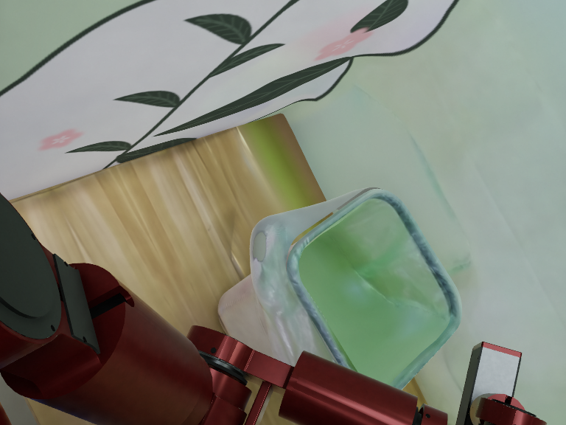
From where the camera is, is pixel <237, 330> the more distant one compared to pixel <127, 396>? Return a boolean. True
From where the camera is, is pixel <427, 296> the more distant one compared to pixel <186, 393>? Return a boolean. True
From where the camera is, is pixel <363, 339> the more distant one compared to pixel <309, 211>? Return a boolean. True
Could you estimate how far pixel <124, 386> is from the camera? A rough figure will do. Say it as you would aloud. Thirty-five centimetres.
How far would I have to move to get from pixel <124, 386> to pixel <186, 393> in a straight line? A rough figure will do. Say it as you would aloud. Seven centimetres.
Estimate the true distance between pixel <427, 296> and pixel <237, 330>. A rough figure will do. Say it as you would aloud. Twenty-eight centimetres.
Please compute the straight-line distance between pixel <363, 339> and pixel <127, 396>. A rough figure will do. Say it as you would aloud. Fifty-eight centimetres.
